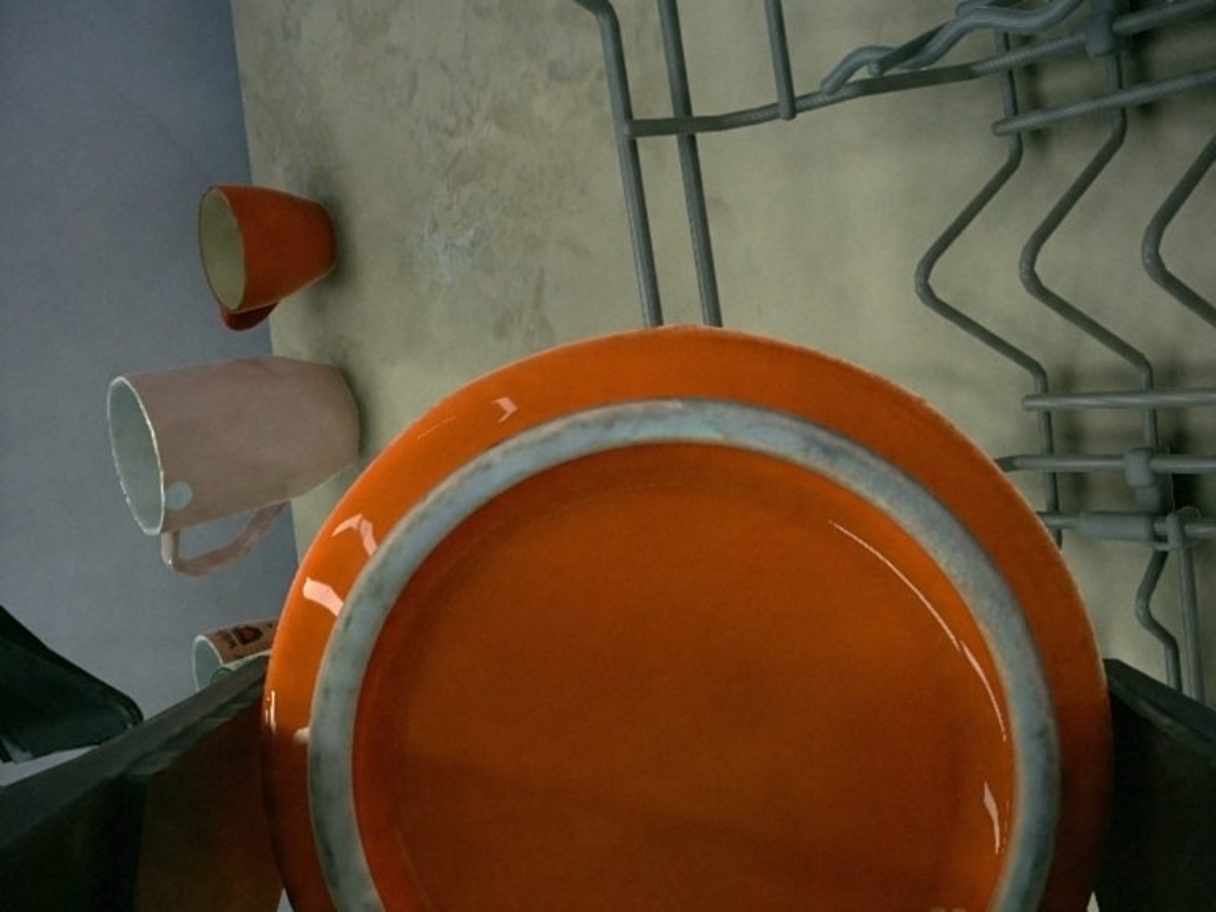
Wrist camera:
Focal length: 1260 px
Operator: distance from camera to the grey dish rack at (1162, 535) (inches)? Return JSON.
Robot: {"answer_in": 11.9}
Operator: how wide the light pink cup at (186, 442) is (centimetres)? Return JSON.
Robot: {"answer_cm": 12.7}
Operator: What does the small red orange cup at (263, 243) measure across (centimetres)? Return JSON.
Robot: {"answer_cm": 7.4}
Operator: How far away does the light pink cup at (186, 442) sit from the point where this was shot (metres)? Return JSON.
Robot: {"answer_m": 0.615}
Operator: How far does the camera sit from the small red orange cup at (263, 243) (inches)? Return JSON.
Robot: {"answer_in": 24.6}
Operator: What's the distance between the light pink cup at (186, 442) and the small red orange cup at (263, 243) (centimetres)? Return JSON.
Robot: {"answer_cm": 10.6}
